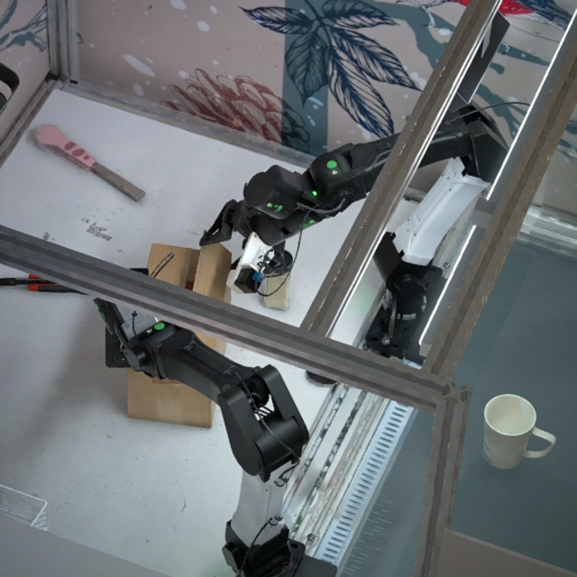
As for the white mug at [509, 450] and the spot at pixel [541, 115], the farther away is the white mug at [509, 450].
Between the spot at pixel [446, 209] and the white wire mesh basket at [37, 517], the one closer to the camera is the white wire mesh basket at [37, 517].
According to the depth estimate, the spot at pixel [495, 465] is 3.64 meters from the camera.
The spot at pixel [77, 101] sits 4.15 meters from the camera.
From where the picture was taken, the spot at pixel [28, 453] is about 3.63 meters away.
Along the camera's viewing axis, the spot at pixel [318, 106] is 4.05 meters out.
